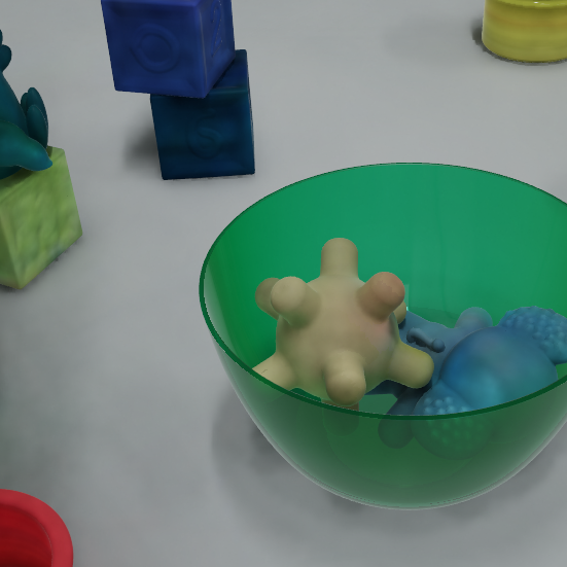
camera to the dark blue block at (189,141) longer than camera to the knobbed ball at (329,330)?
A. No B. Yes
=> B.
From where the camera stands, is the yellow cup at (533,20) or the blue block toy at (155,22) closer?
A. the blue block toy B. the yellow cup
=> A.
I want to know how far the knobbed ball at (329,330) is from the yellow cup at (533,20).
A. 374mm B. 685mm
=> A.
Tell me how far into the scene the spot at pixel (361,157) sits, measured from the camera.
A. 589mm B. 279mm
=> A.
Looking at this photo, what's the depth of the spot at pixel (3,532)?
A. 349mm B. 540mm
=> A.
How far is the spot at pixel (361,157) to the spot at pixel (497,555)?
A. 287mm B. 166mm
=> A.
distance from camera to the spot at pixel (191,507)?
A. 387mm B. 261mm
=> A.
